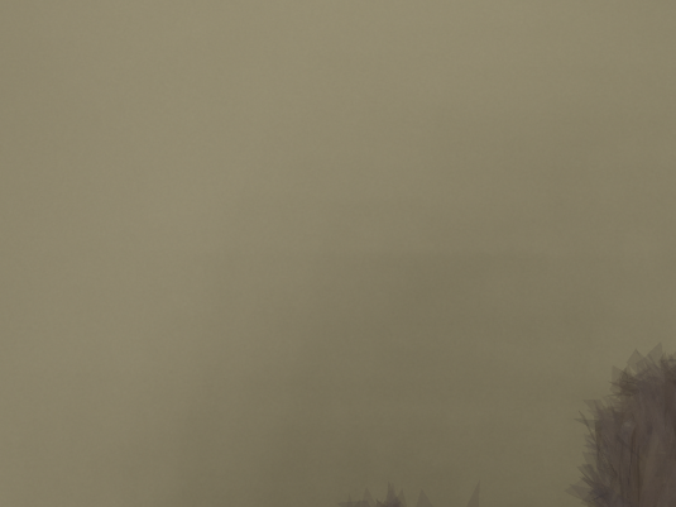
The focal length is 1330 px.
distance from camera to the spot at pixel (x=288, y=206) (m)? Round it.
The depth is 0.37m.
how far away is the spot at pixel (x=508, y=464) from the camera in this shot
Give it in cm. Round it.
The spot at pixel (x=508, y=464) sits about 32cm away.
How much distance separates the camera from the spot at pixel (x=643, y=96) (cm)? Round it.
It's about 39cm away.
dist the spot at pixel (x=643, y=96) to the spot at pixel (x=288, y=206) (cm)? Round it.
About 11cm, straight-line.
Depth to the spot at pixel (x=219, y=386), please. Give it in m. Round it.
Its depth is about 0.33m.
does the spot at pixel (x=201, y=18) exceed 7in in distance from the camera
yes
